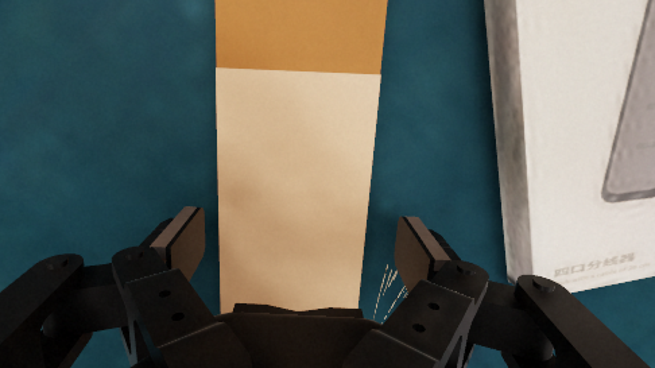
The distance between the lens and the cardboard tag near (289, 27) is 0.139 m.
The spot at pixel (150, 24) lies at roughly 0.136 m from the camera.
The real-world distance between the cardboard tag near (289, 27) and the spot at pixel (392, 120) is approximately 0.058 m.
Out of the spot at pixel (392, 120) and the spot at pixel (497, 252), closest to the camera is the spot at pixel (392, 120).
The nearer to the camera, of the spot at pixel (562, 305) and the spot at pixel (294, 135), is the spot at pixel (562, 305).
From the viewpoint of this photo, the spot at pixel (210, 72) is 0.144 m away.
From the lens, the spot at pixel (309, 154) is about 0.156 m away.
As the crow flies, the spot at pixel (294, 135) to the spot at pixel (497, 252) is 0.114 m.
